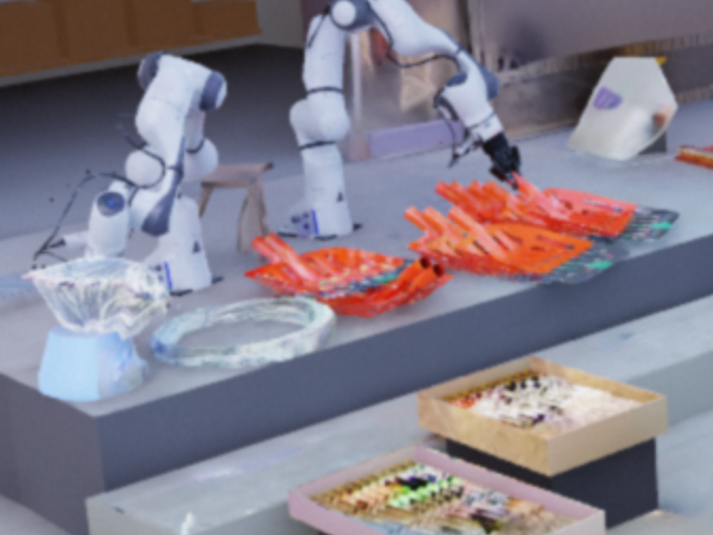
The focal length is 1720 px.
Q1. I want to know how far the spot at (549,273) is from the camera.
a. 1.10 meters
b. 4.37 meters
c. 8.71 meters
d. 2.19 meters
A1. b.

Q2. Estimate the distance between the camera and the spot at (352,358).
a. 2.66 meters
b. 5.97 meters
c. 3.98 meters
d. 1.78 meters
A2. c.

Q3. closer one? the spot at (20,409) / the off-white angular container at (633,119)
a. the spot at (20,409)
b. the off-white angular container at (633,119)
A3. a.

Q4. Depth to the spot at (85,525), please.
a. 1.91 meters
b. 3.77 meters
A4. b.

